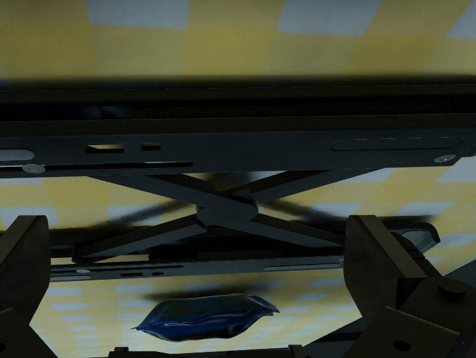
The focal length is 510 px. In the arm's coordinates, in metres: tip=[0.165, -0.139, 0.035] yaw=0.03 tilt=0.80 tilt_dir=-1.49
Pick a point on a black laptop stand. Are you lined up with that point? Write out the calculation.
Black laptop stand: at (329, 127)
Spot straight below the gripper: (193, 148)
Offset right in the picture ~ 0.044 m
Offset up in the picture ~ 0.008 m
Picture right, in the arm's axes = (cos(yaw), sin(yaw)) = (cos(0.03), sin(0.03)) = (1.000, 0.030)
Picture up, in the arm's axes = (-sin(yaw), cos(yaw)) = (-0.030, 1.000)
Move = offset right * picture right + offset up * picture up = 0.044 * (1.000, 0.030) + 0.008 * (-0.030, 1.000) = (0.044, 0.009) m
New position = tip + move = (0.165, -0.139) + (0.044, 0.009) = (0.209, -0.130) m
Length of the move = sqrt(0.044**2 + 0.009**2) = 0.045 m
Lined up (within 0.02 m)? 0.045 >= 0.02, so no
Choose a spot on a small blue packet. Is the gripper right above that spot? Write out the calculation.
Small blue packet: at (200, 324)
Spot straight below the gripper: (193, 148)
Offset right in the picture ~ 0.003 m
Offset up in the picture ~ -0.290 m
Picture right, in the arm's axes = (cos(yaw), sin(yaw)) = (cos(0.03), sin(0.03)) = (1.000, 0.030)
Picture up, in the arm's axes = (-sin(yaw), cos(yaw)) = (-0.030, 1.000)
Move = offset right * picture right + offset up * picture up = 0.003 * (1.000, 0.030) + (-0.290) * (-0.030, 1.000) = (0.012, -0.290) m
New position = tip + move = (0.165, -0.139) + (0.012, -0.290) = (0.177, -0.429) m
Length of the move = sqrt(0.012**2 + (-0.290)**2) = 0.290 m
Lined up (within 0.02 m)? 0.290 >= 0.02, so no
